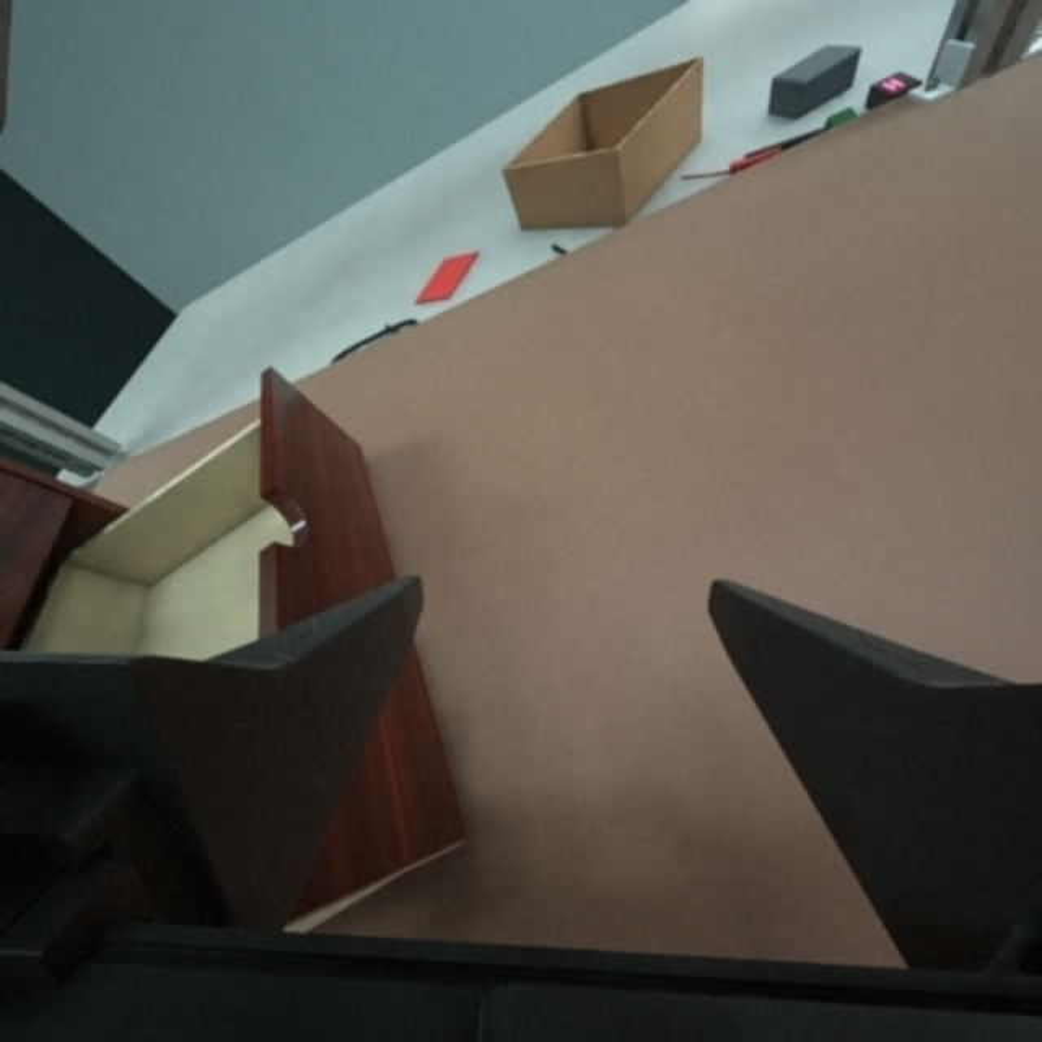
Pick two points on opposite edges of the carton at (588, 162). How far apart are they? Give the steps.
True span ~ 23.7 cm
Edges: (507, 187), (701, 129)
Span in pixels = sqrt((701 - 507)**2 + (187 - 129)**2) = 202 px
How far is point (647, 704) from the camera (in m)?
0.182
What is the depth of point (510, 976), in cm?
3.5
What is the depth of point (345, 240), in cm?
82.9
